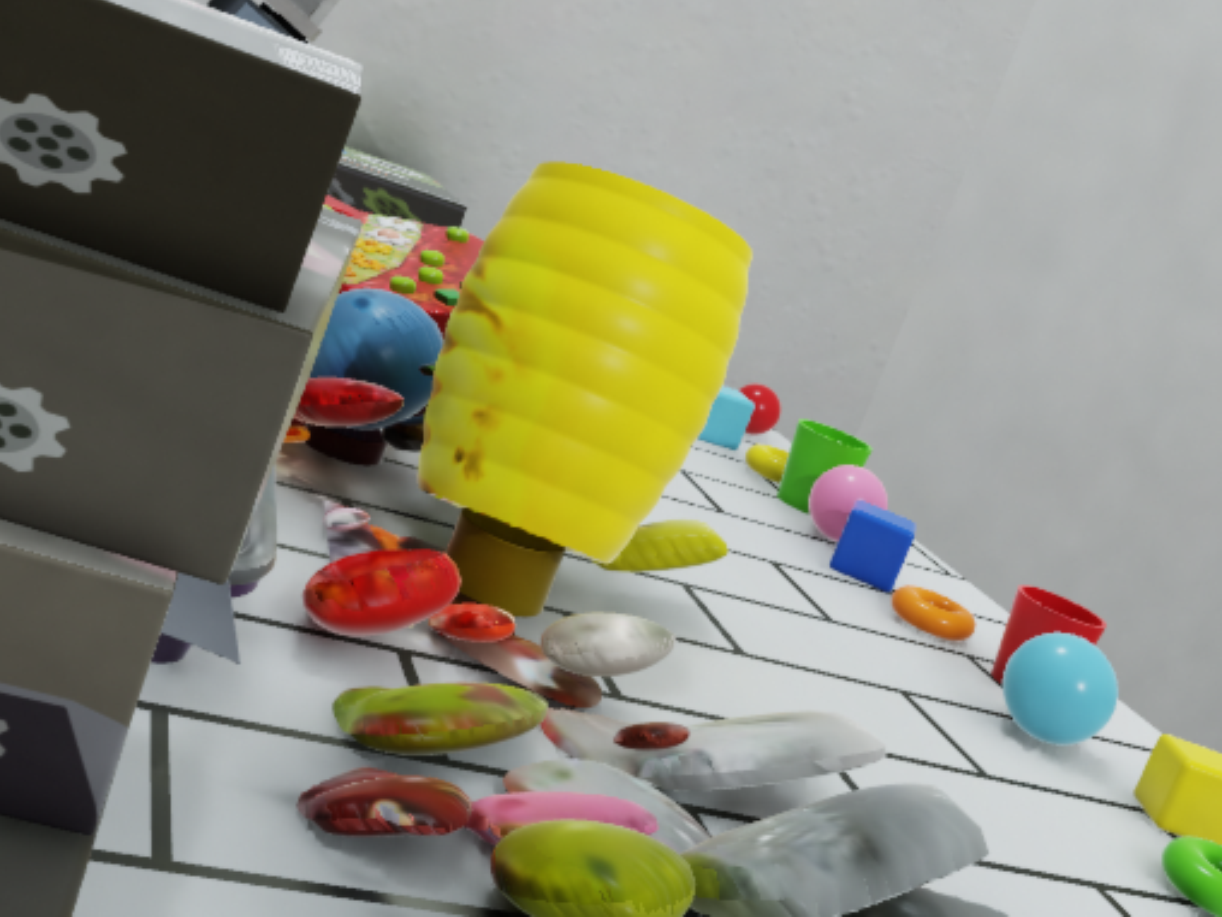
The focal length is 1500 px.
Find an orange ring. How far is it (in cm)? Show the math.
Position in the image: (922, 605)
Endpoints: (892, 593), (971, 632)
Span in pixels = sqrt((971 - 892)**2 + (632 - 593)**2) = 88 px
True span ~ 4.1 cm
Depth = focal length * true span / span in pixels = 1500 * 4.1 / 88 = 69.9 cm
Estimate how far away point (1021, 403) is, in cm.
139.7
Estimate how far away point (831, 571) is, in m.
0.76
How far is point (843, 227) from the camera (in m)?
1.29
